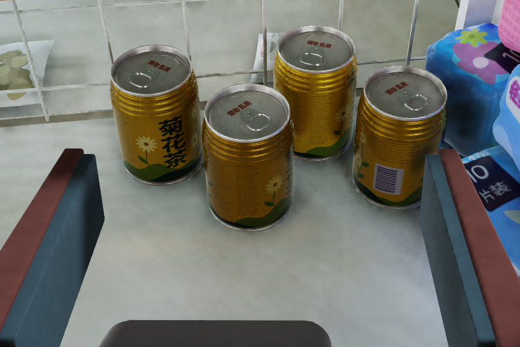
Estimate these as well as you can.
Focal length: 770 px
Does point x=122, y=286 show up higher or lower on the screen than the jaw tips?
lower
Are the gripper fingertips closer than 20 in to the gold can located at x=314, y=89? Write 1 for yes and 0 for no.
1
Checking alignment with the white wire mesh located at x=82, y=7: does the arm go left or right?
left
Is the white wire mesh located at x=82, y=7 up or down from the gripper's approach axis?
down
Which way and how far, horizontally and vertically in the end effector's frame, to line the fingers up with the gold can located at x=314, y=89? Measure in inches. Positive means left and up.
[-1, -6]
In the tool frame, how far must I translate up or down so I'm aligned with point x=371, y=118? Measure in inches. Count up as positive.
-6
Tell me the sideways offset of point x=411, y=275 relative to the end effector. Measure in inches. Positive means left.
-3
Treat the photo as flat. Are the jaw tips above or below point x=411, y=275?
above
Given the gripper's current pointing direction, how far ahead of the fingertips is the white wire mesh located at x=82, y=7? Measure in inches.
15
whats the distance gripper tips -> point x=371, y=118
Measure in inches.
13
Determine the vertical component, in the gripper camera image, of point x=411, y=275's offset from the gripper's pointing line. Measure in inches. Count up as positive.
-10
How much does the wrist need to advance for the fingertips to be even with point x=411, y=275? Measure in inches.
10
